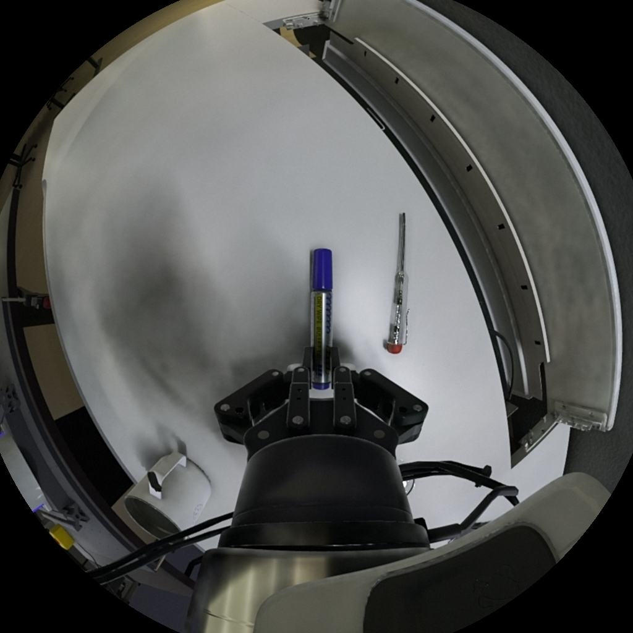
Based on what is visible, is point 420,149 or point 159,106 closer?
point 159,106

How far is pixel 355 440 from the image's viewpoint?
8.2 centimetres

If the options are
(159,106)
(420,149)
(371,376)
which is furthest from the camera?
(420,149)

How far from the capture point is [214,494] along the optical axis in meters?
0.242

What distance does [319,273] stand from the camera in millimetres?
204

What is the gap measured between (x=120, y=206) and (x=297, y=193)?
24.4cm

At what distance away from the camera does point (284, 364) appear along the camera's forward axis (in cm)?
22.8

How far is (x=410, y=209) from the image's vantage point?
218 millimetres

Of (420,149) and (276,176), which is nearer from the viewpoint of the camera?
(276,176)

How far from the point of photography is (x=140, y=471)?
0.794ft

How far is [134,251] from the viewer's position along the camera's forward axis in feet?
0.725

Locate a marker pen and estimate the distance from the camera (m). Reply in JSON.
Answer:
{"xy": [319, 353], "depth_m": 0.207}

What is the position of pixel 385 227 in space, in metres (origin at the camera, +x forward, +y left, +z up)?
(0.219, -0.069, 0.089)

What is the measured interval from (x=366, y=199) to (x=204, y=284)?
186 mm

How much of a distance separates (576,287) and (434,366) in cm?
24.2

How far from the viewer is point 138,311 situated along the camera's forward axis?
22.6 centimetres

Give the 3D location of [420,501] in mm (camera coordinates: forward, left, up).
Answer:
(242, -147, -262)

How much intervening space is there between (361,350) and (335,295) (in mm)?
59
